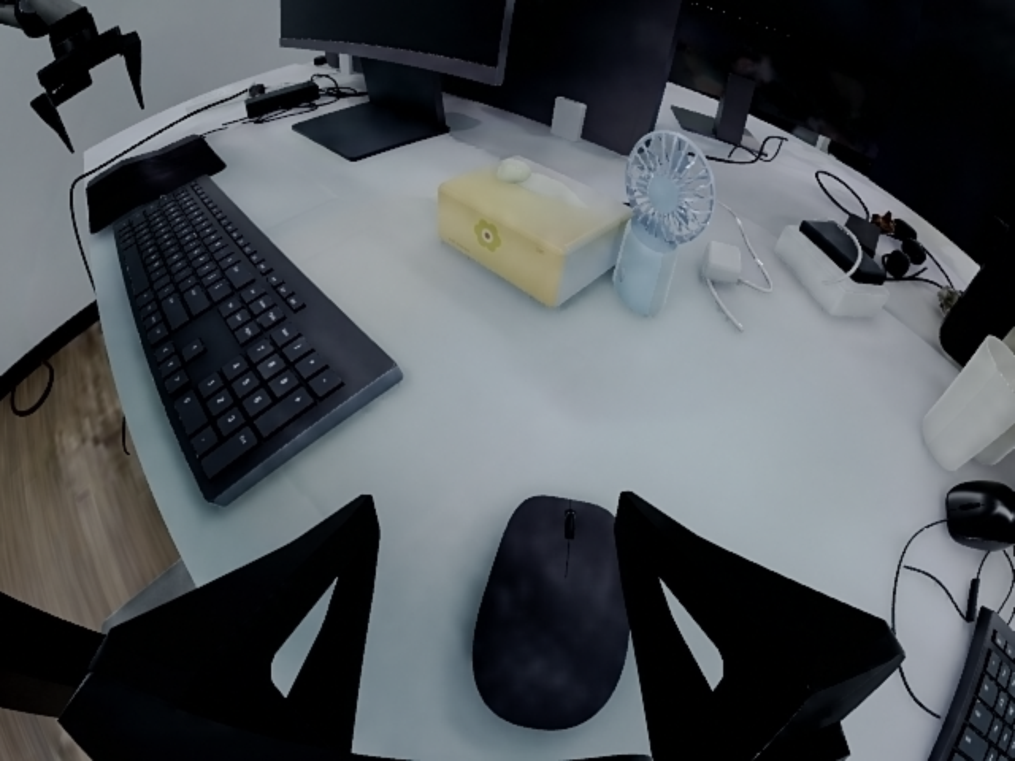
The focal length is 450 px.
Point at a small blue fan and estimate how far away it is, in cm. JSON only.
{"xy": [635, 281], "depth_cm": 30.9}
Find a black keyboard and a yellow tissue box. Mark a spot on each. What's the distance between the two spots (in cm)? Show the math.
Black keyboard: at (194, 284), depth ~ 29.8 cm
Yellow tissue box: at (530, 232), depth ~ 29.4 cm
Gap in the image plane ~ 26.8 cm
Depth gap = 29.8 - 29.4 = 0.4 cm
Straight-line distance = sqrt(gap in the image plane**2 + depth gap**2) = sqrt(26.8**2 + 0.4**2) = 26.8 cm
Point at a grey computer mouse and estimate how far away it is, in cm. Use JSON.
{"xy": [547, 611], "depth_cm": 16.2}
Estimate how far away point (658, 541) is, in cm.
8.2
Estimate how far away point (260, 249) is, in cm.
32.7
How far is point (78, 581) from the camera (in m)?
0.74
